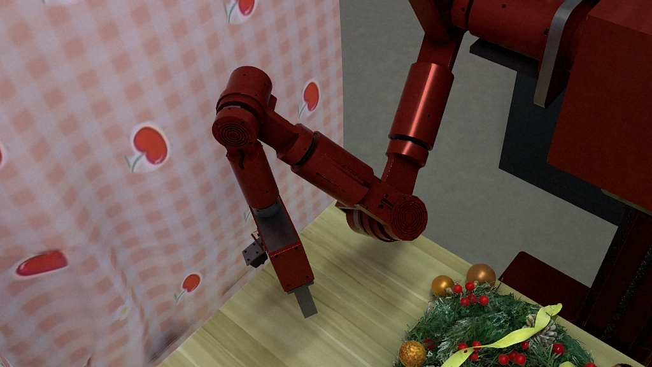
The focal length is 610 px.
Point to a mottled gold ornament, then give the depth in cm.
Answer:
(409, 356), 85.0 cm

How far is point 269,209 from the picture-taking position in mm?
762

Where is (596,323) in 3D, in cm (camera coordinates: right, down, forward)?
(62.0, 32.2, 139.2)

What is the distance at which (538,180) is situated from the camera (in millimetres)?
2075

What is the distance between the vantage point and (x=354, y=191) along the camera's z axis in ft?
2.47

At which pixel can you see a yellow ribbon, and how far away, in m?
(544, 318), 0.873 m

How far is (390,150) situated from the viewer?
0.85 m

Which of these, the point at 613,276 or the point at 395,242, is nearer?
the point at 395,242

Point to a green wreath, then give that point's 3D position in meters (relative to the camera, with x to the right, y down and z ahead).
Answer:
(492, 324), at (0.250, 0.212, 0.911)

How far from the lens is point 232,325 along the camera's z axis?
0.99 metres

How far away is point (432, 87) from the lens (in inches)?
33.58

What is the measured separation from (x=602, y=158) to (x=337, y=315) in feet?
1.54

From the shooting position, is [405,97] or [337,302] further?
[337,302]

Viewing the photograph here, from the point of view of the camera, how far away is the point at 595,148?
741 millimetres

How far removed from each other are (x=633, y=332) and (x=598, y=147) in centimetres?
77.3

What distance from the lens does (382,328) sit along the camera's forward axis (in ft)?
3.17

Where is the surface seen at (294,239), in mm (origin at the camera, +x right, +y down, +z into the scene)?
(-38, 67, 733)

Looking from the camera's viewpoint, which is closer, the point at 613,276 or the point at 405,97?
the point at 405,97

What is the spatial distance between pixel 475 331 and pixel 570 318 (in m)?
0.70

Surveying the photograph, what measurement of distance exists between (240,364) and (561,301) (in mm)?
919
